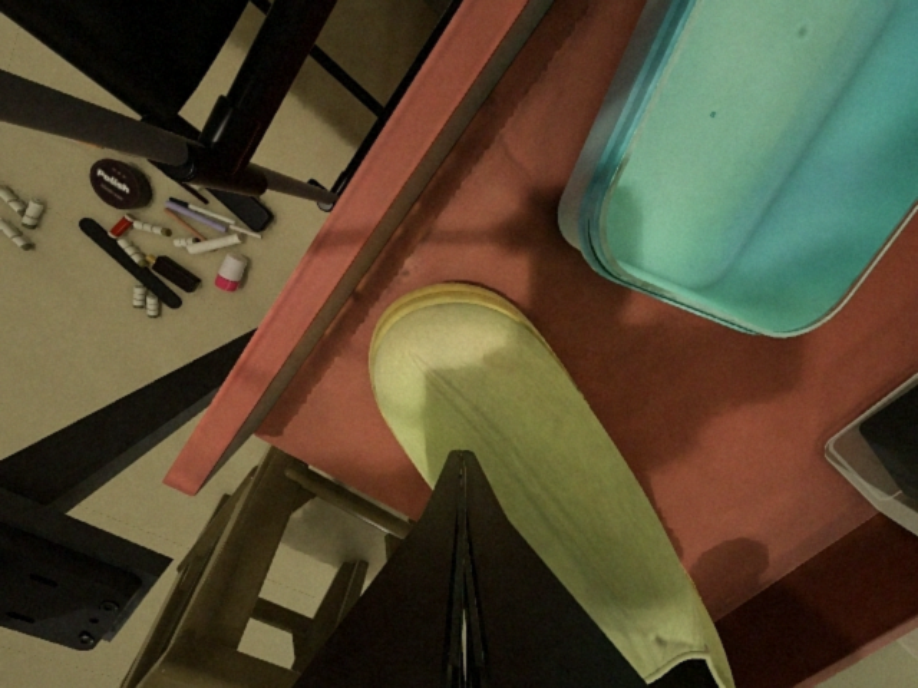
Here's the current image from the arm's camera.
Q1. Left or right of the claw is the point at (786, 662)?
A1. I'm going with right.

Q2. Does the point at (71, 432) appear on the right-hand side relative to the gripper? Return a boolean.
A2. false

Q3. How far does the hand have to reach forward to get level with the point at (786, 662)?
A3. It's 41 mm.

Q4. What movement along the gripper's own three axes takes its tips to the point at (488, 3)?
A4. 10 mm to the right, 127 mm up and 53 mm forward, gripper frame.

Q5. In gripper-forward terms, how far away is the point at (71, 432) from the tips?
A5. 127 mm forward.

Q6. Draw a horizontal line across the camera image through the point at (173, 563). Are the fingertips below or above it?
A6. In the camera image, the fingertips are above the point at (173, 563).

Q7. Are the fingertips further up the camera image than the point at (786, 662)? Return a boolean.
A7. True.

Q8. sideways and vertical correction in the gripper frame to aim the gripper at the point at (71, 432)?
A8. To center the point at (71, 432) on the tool axis, the gripper moves 298 mm to the left and 88 mm down.

